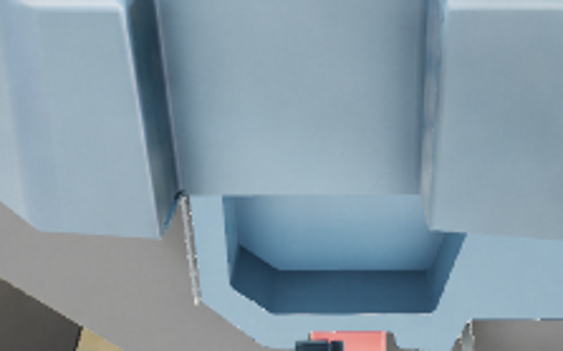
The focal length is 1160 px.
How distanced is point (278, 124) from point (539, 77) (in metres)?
0.04

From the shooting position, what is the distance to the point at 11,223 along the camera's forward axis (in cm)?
58.4

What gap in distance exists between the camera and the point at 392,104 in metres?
0.19

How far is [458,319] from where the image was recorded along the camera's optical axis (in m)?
0.54

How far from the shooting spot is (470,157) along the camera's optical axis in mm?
181

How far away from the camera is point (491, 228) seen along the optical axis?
18.7 cm

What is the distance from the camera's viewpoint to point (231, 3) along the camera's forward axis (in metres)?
0.18

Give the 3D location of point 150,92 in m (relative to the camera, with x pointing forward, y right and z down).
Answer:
(0.185, -0.020, -0.013)

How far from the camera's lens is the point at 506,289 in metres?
0.53

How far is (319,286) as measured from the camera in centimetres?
56.0

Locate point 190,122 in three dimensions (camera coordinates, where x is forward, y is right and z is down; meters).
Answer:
(0.193, -0.015, -0.009)

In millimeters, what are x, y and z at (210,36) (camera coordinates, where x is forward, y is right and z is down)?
(184, -11, -22)

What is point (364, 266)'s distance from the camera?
0.57 metres
